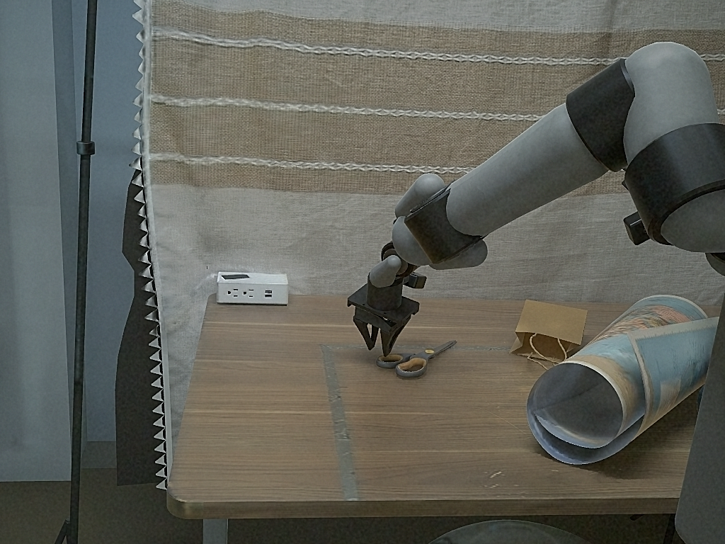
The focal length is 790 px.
Question: Identify the one closer to the camera: the scissors at (402, 363) or the spot at pixel (284, 471). Reply in plain English.
Answer: Looking at the scissors at (402, 363) and the spot at pixel (284, 471), what sits nearer the lens is the spot at pixel (284, 471).

Question: whether the spot at pixel (663, 361) is farther from the viewer than the brown paper bag at (543, 330)
(Y/N)
Answer: N

Question: For this image, is the camera closer to the spot at pixel (49, 325) or not, when compared with the white box at (271, 290)? (Y/N)
Answer: N

